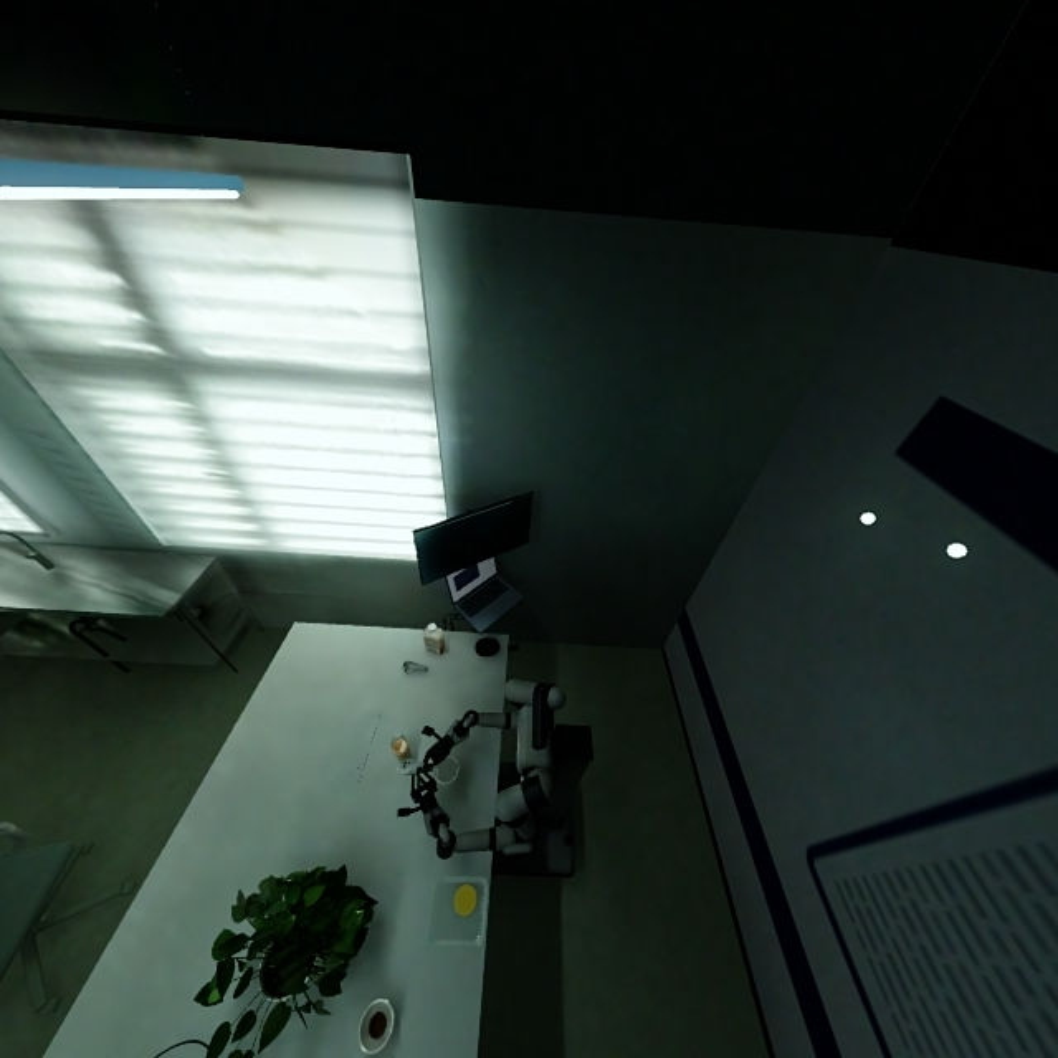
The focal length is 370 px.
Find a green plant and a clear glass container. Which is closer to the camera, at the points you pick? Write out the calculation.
Green plant: pixel (349, 908), depth ~ 112.8 cm
Clear glass container: pixel (463, 921), depth ~ 128.8 cm
Depths: 112.8 < 128.8
Closer to the camera: green plant
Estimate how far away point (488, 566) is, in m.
2.195
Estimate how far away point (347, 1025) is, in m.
1.117
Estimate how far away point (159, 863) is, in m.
1.350
